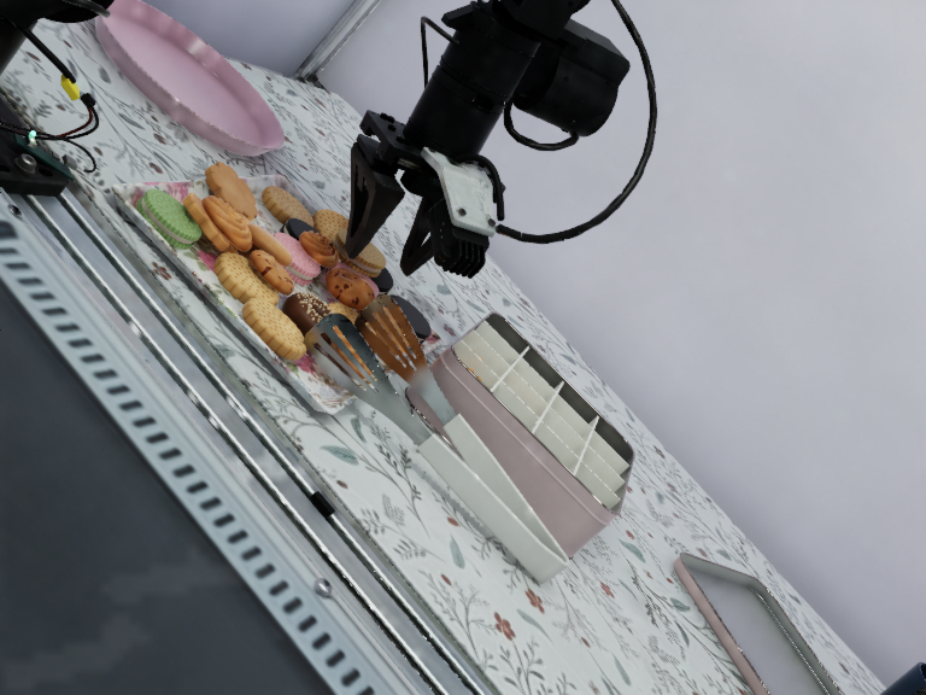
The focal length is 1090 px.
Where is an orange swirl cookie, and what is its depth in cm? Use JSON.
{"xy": [317, 241], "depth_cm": 87.0}
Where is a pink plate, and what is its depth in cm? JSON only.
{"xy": [187, 83], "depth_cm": 100.0}
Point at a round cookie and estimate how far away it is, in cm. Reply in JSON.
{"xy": [265, 240], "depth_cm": 78.8}
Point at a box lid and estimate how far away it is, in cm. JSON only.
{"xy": [752, 643], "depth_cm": 100.9}
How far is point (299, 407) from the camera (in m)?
0.71
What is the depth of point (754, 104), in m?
1.26
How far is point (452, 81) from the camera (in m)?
0.76
